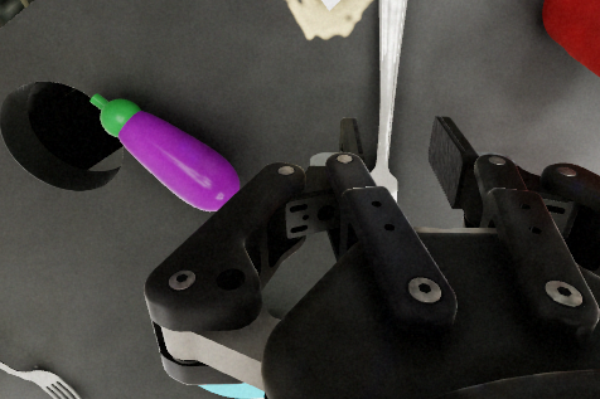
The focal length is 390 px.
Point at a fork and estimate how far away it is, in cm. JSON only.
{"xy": [388, 52], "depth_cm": 19.6}
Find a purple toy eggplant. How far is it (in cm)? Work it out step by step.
Position in the image: (187, 164)
Opposite edges: (147, 168), (177, 127)
Apparent size = √((177 - 147)² + (168 - 127)²) = 51 px
Physical size ≈ 2.7 cm
Depth = focal length · physical size / apparent size = 390 · 2.7 / 51 = 20.6 cm
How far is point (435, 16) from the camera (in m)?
0.194
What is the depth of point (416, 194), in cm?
24.2
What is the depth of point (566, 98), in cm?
21.1
